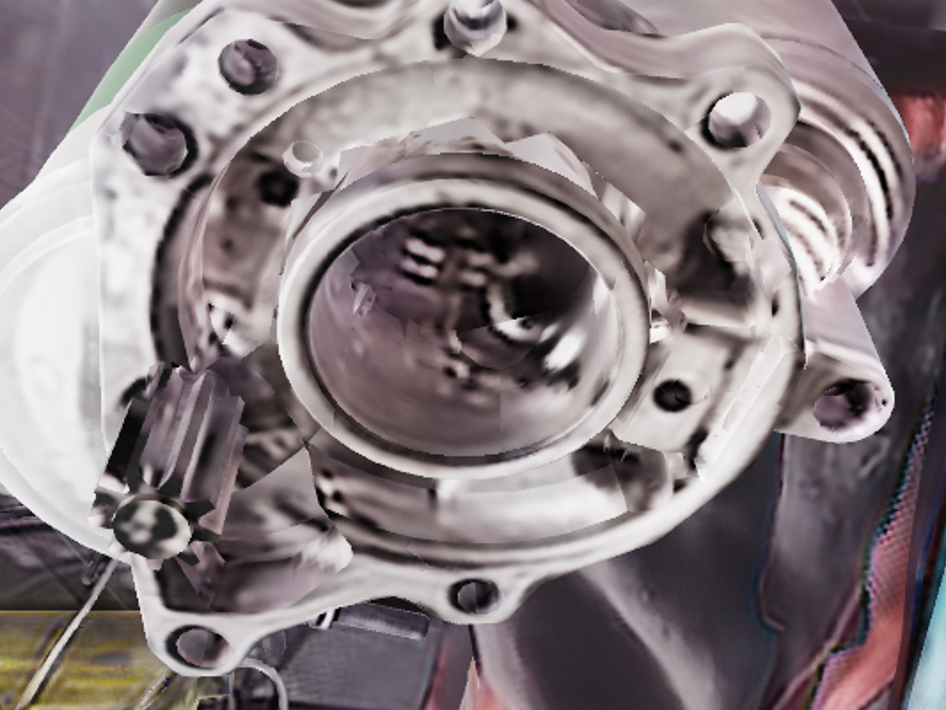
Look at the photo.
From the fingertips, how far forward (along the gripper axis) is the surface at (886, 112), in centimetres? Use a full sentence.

Along where the gripper points, the separation between its tips and the surface at (886, 112) is 6.7 centimetres.

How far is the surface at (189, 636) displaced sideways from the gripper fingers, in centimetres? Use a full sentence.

Centering the tool tip on the surface at (189, 636) calls for a sideways translation of 3.4 centimetres to the left.

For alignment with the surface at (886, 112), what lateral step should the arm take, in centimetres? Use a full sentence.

The side offset from the fingertips to the surface at (886, 112) works out to 5.9 centimetres to the right.

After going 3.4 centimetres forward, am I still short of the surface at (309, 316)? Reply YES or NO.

YES.

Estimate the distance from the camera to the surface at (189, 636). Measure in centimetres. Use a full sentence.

Measured from the camera, the surface at (189, 636) is 18.4 centimetres away.

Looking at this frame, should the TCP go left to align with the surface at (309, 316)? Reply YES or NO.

YES.

